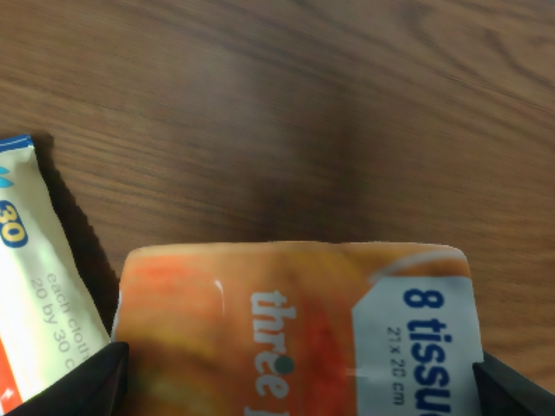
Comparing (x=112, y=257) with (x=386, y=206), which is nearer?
(x=112, y=257)

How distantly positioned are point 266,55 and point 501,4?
21.6 centimetres

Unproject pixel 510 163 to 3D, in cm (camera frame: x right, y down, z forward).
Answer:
(16.9, -3.2, 29.0)

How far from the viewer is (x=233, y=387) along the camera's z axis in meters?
0.075

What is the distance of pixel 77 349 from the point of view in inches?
5.96

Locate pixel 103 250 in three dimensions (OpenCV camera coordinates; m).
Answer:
(-0.092, 0.022, 0.195)

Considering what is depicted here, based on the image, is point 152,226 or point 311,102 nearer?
point 152,226

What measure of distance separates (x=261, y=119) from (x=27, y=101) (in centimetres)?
13.1

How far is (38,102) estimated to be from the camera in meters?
0.207

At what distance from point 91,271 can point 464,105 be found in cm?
27.5

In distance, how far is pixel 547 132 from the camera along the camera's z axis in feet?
1.015

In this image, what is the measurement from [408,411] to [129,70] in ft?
0.744

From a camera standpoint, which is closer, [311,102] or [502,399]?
[502,399]

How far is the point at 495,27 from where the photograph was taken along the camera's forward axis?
0.325m

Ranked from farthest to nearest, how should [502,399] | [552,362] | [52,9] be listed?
1. [552,362]
2. [52,9]
3. [502,399]

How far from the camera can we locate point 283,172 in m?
0.237

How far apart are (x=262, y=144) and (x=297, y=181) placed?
31mm

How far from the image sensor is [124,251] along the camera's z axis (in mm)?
198

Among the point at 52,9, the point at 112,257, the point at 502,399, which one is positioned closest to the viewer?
the point at 502,399

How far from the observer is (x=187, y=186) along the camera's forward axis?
217 millimetres

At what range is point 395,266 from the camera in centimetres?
7.7

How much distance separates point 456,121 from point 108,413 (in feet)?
0.946

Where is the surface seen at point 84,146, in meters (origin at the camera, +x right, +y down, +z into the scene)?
(-0.107, -0.034, 0.207)
